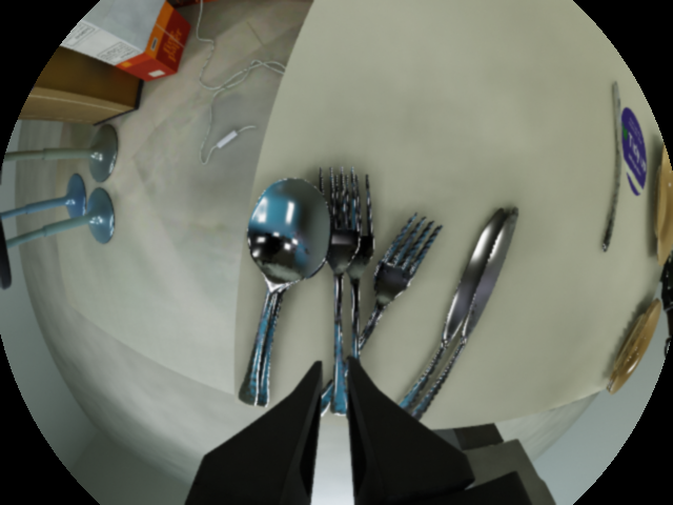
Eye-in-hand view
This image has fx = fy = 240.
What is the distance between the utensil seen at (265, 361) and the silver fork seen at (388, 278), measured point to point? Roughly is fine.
roughly 4 inches
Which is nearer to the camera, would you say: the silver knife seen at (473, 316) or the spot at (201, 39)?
the silver knife seen at (473, 316)
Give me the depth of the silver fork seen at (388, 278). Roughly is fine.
roughly 6 inches
